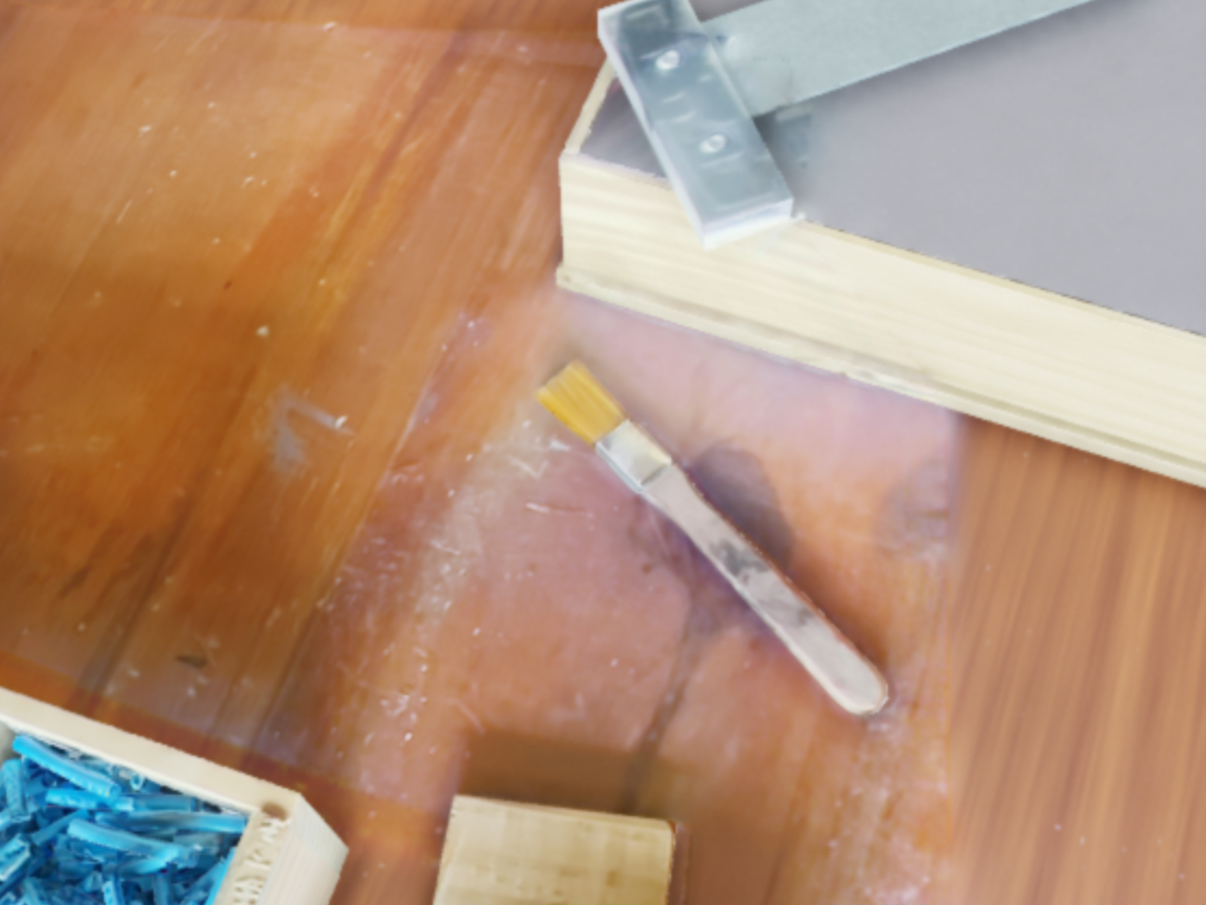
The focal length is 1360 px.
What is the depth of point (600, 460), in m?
0.384
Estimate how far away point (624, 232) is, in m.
0.377
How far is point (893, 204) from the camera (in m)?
0.347
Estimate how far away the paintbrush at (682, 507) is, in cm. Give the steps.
Real size ≈ 12.9 cm
Edge pixels: (553, 376), (880, 708)
Size in pixels = √((880 - 553)² + (708 - 376)²) = 466 px
Distance = focal length × real size / size in pixels = 1360 × 12.9 / 466 = 37.6 cm
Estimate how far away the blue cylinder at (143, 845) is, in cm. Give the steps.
Real size ≈ 2.9 cm
Edge pixels: (69, 826), (197, 859)
Size in pixels = √((197 - 69)² + (859 - 826)²) = 132 px
Distance = focal length × real size / size in pixels = 1360 × 2.9 / 132 = 29.9 cm
